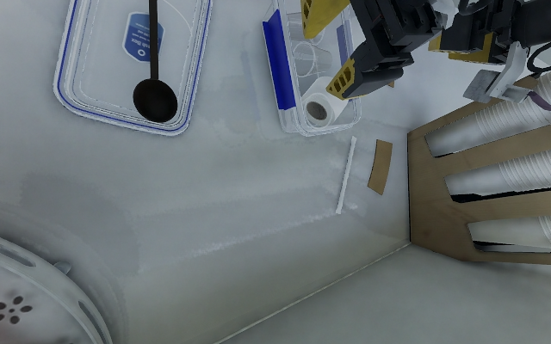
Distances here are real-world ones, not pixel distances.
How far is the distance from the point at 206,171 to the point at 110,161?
0.103 m

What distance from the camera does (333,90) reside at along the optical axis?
21.5 cm

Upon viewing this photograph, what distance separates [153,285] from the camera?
0.253 metres

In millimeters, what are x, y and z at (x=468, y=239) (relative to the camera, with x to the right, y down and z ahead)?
(400, 140, 423)

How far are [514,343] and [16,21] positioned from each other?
25.71 inches

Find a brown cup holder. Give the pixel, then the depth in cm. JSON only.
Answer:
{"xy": [443, 227], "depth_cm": 45.9}

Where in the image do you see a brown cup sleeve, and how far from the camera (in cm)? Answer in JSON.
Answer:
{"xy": [377, 175], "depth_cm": 45.3}

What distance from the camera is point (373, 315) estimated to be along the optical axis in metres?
0.320

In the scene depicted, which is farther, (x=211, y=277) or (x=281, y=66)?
(x=211, y=277)

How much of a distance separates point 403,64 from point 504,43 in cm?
23.4

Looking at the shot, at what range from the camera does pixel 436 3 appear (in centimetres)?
15.8

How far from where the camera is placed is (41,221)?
203 millimetres

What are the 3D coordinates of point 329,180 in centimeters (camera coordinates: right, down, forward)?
(10.2, 1.5, 38.7)

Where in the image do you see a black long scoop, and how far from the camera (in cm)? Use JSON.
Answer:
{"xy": [152, 89], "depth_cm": 22.7}

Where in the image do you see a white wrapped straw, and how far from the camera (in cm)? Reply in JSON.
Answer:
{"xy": [351, 148], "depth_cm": 40.6}

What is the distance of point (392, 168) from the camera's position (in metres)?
0.483

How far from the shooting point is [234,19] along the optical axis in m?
0.287

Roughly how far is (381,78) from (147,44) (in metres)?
0.249

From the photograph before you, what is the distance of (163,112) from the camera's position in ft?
0.775

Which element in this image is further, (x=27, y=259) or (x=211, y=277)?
(x=211, y=277)

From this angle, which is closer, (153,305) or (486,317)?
(153,305)
